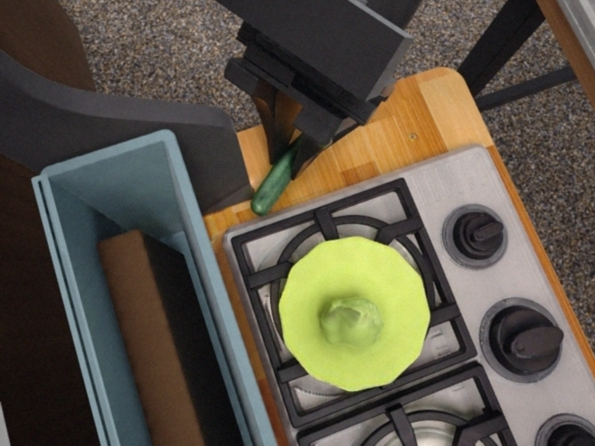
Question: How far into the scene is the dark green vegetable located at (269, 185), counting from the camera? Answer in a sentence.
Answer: The depth of the dark green vegetable located at (269, 185) is 32.5 cm.

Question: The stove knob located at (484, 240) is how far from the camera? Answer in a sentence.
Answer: In this image, the depth of the stove knob located at (484, 240) is roughly 31.2 cm.

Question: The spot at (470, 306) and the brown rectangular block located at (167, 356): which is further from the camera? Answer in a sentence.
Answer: In this photo, of the spot at (470, 306) and the brown rectangular block located at (167, 356), the more distant one is the spot at (470, 306).

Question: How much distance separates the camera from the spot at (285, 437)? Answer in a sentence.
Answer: The distance between the lens and the spot at (285, 437) is 30.7 cm.

